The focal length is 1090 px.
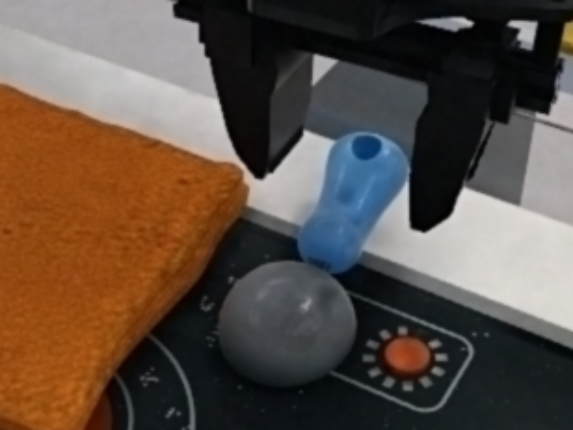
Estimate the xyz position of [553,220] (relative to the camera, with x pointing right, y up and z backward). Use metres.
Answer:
(0.082, -0.002, -0.330)

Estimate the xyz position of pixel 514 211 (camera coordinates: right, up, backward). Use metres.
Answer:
(0.070, 0.001, -0.334)

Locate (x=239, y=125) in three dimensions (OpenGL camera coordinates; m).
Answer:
(-0.012, 0.023, -0.285)

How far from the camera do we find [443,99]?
0.836 feet

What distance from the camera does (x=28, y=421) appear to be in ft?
0.854

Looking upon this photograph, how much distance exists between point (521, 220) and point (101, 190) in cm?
12.5

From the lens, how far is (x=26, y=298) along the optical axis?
11.37 inches

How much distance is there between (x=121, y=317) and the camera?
0.285 metres

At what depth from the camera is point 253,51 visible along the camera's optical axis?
0.882ft

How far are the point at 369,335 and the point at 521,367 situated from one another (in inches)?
1.62

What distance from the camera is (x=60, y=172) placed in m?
0.326

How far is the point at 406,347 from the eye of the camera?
11.17 inches

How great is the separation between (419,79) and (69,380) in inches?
4.39

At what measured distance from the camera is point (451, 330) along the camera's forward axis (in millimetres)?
291

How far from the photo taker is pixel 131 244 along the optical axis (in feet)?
0.999
